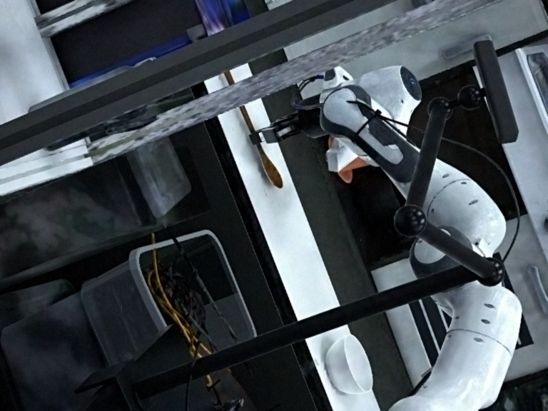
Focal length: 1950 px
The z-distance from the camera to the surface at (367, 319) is 12.5 ft.
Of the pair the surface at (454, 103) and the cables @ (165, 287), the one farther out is the cables @ (165, 287).
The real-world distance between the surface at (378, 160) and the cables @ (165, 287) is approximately 2.5 ft.
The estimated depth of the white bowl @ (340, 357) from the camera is 11.9 ft.
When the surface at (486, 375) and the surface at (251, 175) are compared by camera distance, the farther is the surface at (251, 175).
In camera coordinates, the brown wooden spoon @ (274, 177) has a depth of 12.2 ft.
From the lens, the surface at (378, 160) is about 10.9 ft away.
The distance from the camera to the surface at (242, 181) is 11.8 ft.
